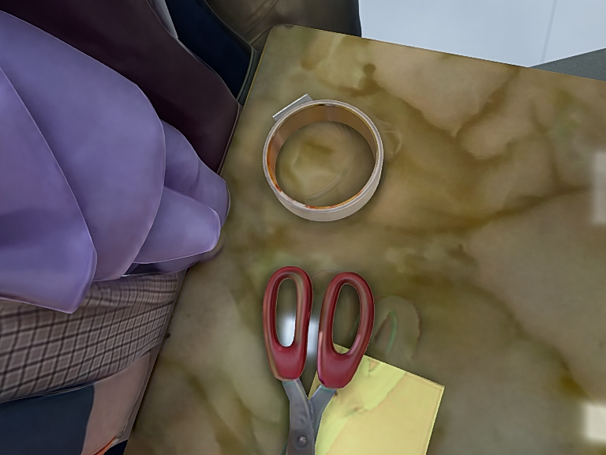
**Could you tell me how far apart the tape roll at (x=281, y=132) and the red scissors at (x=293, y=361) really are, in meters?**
about 0.165 m

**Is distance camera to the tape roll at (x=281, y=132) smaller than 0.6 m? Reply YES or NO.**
YES

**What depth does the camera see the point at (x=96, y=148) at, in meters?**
about 0.157 m

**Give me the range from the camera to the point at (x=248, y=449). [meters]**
about 0.284 m

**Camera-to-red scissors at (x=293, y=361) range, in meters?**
about 0.283 m

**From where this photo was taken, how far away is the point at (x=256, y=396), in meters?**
about 0.291 m

